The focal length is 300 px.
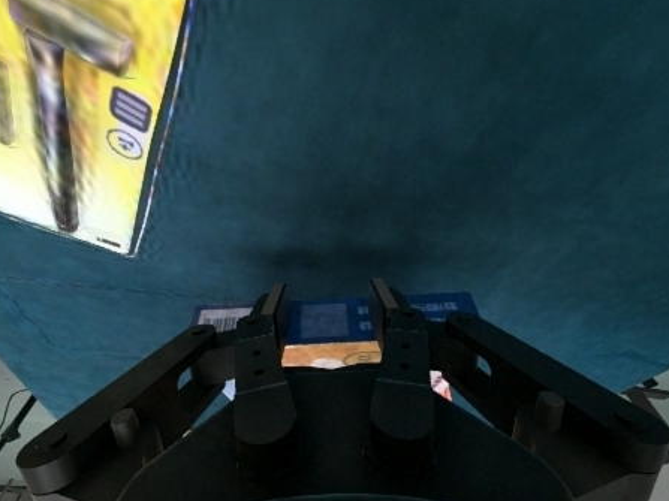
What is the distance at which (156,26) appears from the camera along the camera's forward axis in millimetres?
127

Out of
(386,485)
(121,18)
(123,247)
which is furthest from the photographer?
(123,247)

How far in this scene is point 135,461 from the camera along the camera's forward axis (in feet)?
0.211

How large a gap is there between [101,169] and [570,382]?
8.80 inches

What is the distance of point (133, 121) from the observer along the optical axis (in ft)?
0.494

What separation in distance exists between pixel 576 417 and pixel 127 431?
0.336 ft

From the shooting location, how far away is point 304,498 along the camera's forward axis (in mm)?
27

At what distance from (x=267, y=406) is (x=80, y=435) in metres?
0.044

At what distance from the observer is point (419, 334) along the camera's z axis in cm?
9.0

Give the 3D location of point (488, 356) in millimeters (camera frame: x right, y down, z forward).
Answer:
(45, 31, 91)

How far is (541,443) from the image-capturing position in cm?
6.8

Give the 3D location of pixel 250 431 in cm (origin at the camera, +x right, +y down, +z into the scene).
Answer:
(-1.6, 3.4, 5.4)

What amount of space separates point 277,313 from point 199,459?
6.6 cm

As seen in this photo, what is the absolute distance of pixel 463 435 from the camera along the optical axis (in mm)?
62

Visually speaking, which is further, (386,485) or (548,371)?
(548,371)

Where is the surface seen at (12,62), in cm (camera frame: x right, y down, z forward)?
(-14.4, -8.4, 13.2)

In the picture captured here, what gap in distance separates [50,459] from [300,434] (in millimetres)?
51

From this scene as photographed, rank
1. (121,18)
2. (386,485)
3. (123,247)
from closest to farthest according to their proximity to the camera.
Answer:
(386,485)
(121,18)
(123,247)

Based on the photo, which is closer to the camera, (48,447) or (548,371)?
(48,447)

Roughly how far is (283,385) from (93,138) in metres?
0.170

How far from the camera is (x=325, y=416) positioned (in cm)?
6.8

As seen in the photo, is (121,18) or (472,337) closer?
(472,337)

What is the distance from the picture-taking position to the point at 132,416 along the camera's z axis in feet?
0.224
